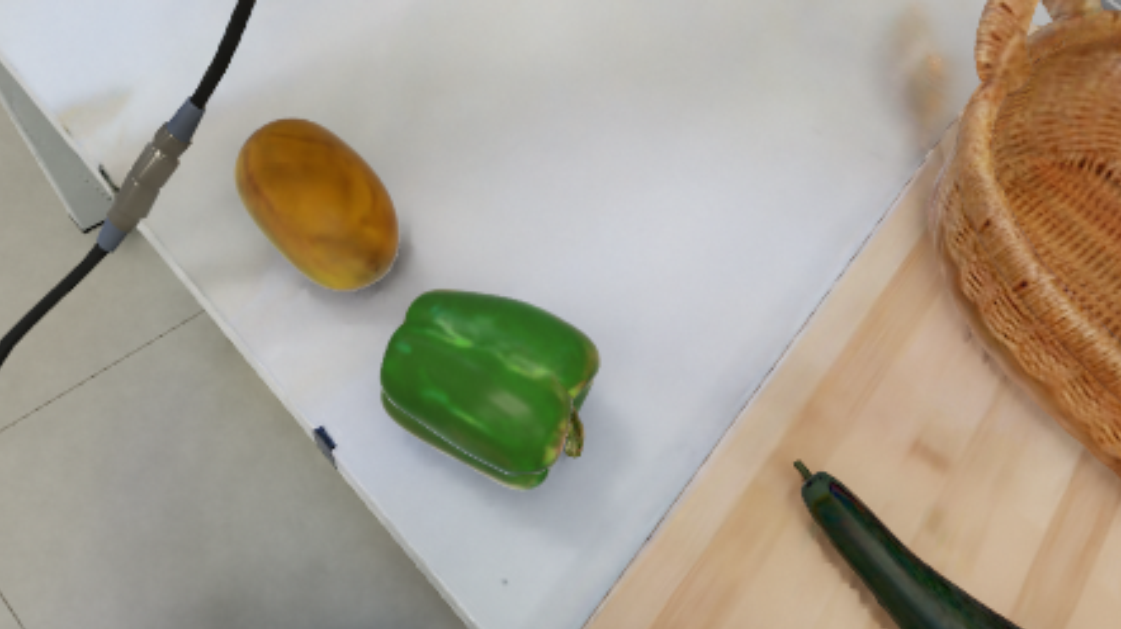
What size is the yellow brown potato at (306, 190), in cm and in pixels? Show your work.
Physical size ~ 8.8 cm
Endpoints: (251, 135), (388, 272)
Size in the image = sqrt((388 - 251)**2 + (272 - 135)**2) = 194 px
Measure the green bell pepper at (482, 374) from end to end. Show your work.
Physical size ~ 8.9 cm
Endpoints: (398, 329), (582, 429)
Size in the image = sqrt((582 - 398)**2 + (429 - 329)**2) = 209 px
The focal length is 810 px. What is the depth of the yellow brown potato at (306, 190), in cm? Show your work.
Distance = focal length * physical size / size in the image = 810 * 8.8 / 194 = 36.7 cm
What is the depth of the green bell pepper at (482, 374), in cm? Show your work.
Distance = focal length * physical size / size in the image = 810 * 8.9 / 209 = 34.5 cm
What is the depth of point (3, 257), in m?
0.983
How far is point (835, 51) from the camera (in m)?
0.538
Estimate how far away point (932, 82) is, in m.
0.538
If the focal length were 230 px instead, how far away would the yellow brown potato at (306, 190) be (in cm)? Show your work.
Distance = focal length * physical size / size in the image = 230 * 8.8 / 194 = 10.4 cm
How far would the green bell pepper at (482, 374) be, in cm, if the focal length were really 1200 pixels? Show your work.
Distance = focal length * physical size / size in the image = 1200 * 8.9 / 209 = 51.1 cm
